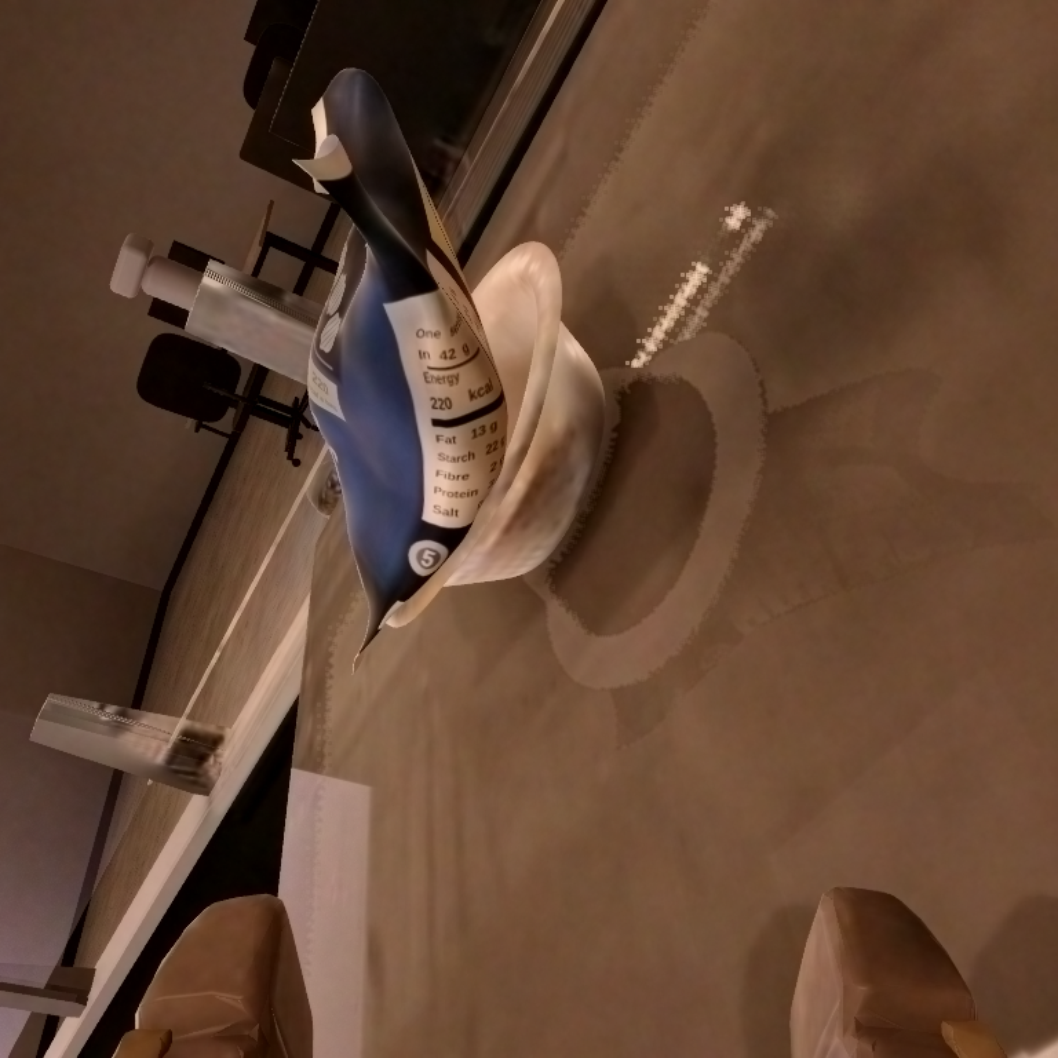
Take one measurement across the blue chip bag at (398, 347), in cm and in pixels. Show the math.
True span ≈ 15.5 cm
Opposite edges: (353, 67), (435, 572)
Apparent span = √((435 - 353)² + (572 - 67)²) = 512 px
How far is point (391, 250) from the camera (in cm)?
24.1
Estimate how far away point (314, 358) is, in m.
0.310
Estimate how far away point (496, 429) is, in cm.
28.7
